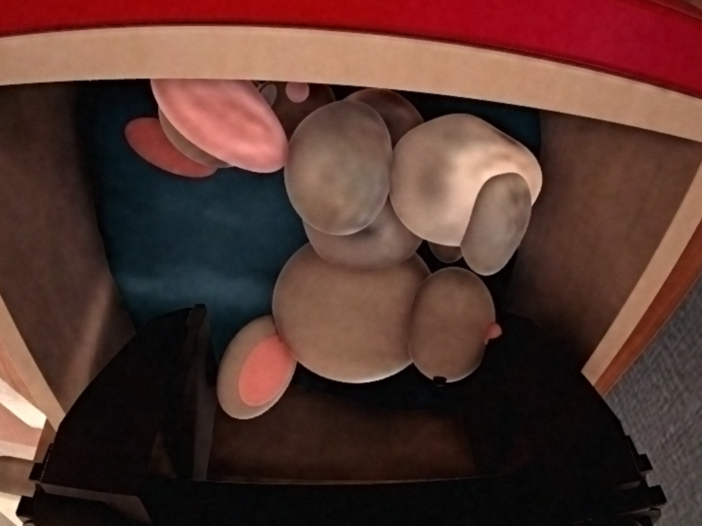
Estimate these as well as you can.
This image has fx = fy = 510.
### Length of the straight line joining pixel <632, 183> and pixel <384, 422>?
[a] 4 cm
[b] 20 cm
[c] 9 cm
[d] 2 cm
[c] 9 cm

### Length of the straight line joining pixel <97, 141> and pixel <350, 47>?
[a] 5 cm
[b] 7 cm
[b] 7 cm

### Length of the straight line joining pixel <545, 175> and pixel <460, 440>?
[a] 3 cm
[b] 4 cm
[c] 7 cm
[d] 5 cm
[c] 7 cm

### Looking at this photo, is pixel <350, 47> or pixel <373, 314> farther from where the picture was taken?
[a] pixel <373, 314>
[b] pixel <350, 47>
[a] pixel <373, 314>

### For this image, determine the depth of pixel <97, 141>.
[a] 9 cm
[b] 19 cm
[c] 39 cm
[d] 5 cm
[a] 9 cm

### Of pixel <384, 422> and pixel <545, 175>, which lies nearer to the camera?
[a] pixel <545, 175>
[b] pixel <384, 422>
[a] pixel <545, 175>

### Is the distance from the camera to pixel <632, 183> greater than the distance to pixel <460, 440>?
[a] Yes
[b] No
[b] No

